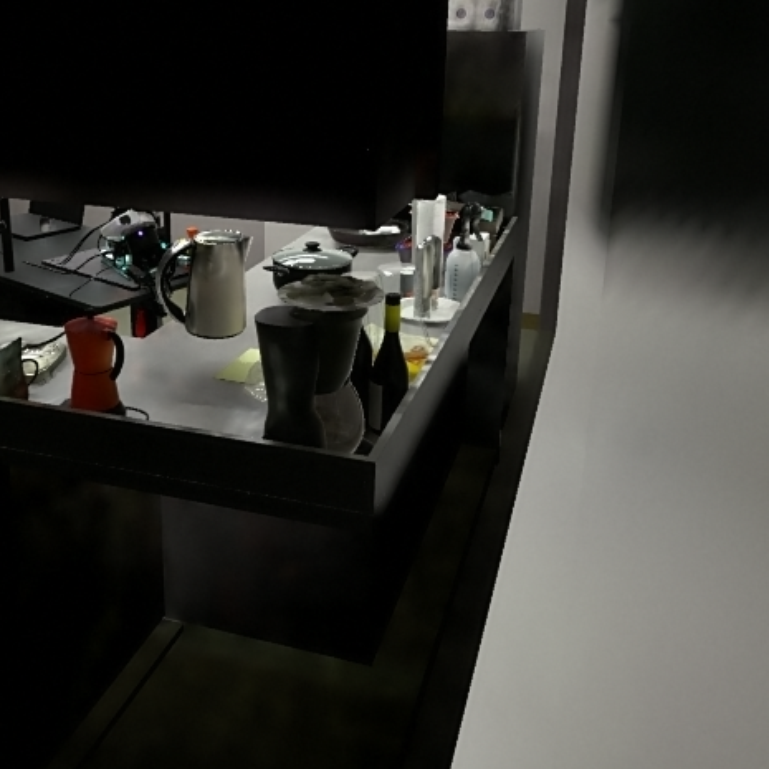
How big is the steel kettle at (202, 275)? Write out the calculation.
True span ≈ 24.9 cm
Edges: (198, 337), (206, 230)
Span in the image = √((206 − 198)² + (337 − 230)²) = 107 px
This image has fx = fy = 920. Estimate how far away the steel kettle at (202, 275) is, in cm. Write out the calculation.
Distance = focal length × true span / span in the image = 920 × 24.9 / 107 = 214.1 cm
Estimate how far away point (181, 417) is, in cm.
193.4
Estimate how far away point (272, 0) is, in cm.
139.4
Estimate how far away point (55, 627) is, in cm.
203.8
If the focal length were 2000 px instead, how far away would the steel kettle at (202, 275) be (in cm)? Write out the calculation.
Distance = focal length × true span / span in the image = 2000 × 24.9 / 107 = 465.4 cm
